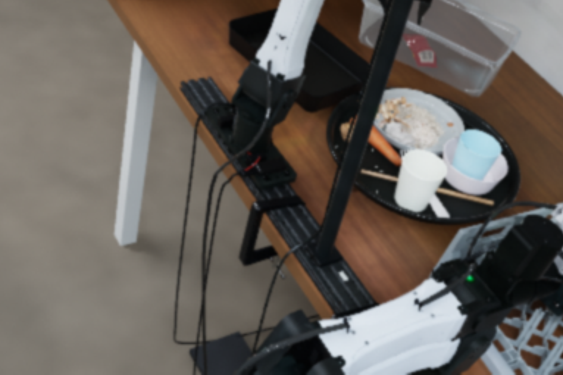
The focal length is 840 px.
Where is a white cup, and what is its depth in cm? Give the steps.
Pixel: (412, 183)
Opposite edges: (398, 175), (439, 185)
Size in the image = sqrt((439 - 398)^2 + (185 - 175)^2) = 42 px
True size: about 7.0 cm
Depth = focal length * true size / size in the image = 840 * 7.0 / 42 = 140.0 cm
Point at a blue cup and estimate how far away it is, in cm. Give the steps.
Pixel: (477, 159)
Opposite edges: (457, 145), (493, 163)
Size in the image = sqrt((493 - 457)^2 + (163 - 145)^2) = 40 px
True size: about 6.9 cm
Depth = focal length * true size / size in the image = 840 * 6.9 / 40 = 144.9 cm
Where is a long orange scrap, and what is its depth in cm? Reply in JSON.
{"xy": [379, 144], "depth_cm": 149.2}
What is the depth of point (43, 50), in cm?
268.4
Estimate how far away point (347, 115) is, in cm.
156.4
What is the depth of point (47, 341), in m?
1.905
